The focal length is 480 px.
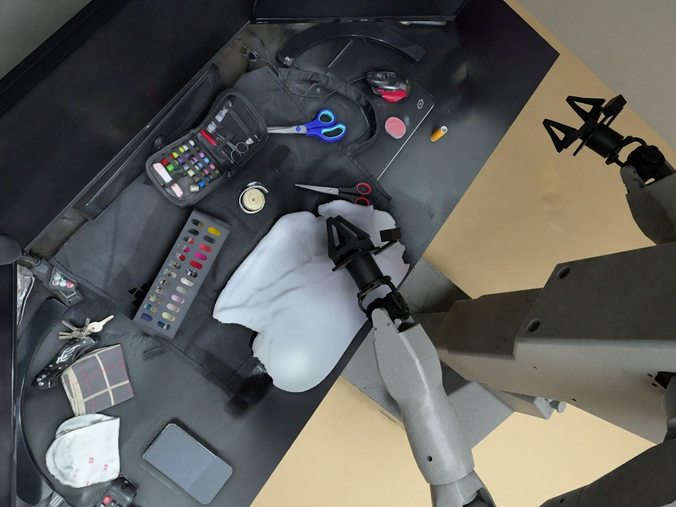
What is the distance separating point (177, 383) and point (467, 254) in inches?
55.22

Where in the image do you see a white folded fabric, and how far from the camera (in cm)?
(83,461), 89.3 cm

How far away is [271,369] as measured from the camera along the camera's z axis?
100.3cm

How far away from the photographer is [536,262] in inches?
83.81

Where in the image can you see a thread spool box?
[151, 326]

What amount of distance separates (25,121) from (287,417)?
0.722 m

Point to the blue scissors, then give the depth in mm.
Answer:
[316,127], 1117 mm

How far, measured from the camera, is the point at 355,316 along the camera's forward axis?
3.503ft

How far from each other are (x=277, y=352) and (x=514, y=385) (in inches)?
20.91

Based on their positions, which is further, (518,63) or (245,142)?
(518,63)

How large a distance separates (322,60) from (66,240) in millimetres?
699

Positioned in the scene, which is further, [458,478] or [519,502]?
[519,502]

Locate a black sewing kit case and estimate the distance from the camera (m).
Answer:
(244, 123), 0.981 m

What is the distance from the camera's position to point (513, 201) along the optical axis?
2145 mm

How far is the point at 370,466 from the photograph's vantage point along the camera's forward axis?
1792mm

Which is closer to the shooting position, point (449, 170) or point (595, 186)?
point (449, 170)

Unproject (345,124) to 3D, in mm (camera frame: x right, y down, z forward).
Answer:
(17, -307, 1153)

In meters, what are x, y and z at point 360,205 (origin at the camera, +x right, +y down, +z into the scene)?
(0.052, -0.112, 1.116)

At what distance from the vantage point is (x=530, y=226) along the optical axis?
84.66 inches

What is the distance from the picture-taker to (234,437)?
98.4 centimetres

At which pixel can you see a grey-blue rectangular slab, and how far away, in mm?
(169, 458), 934 mm

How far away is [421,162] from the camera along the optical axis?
3.937 ft

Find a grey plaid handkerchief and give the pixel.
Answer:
(104, 384)
